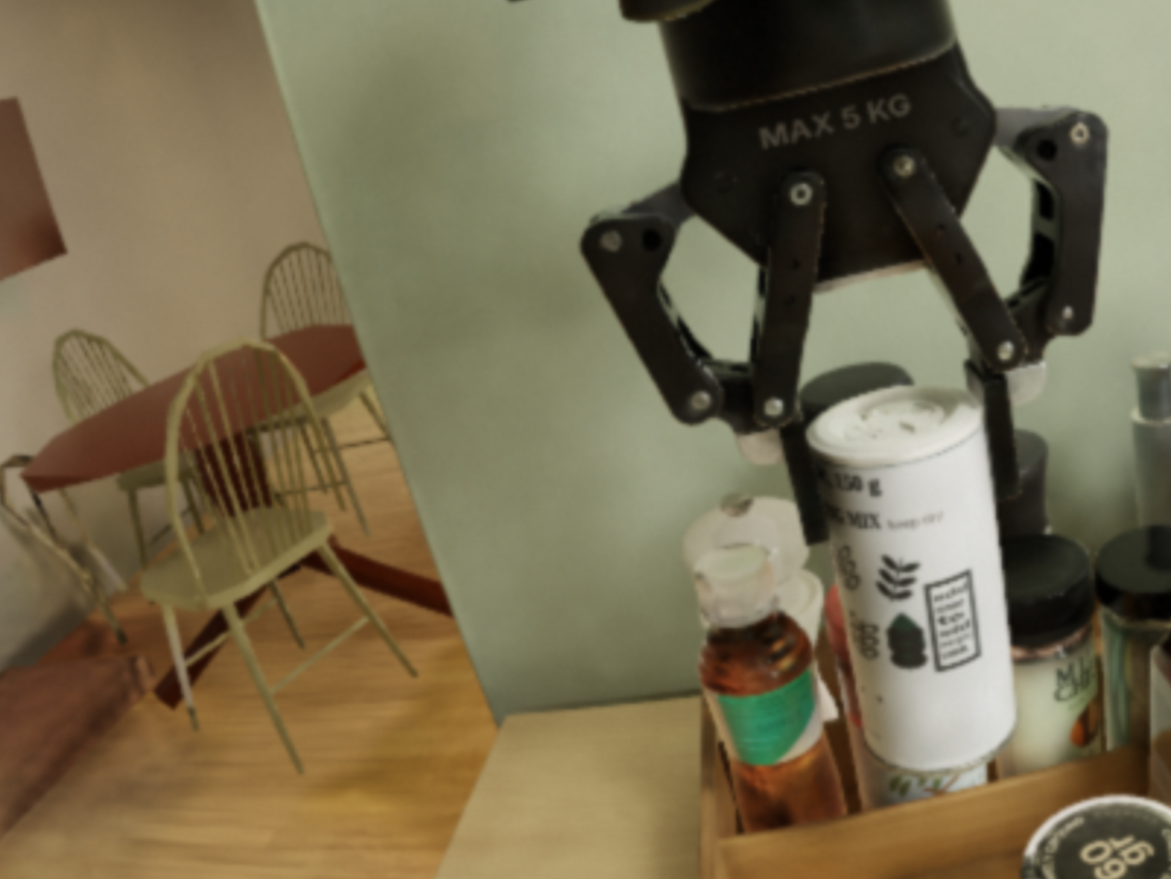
Q1. To grasp the white shaker container located at (x=924, y=570), what opening width is needed? [m] Roughly is fine.
A1. 0.05m

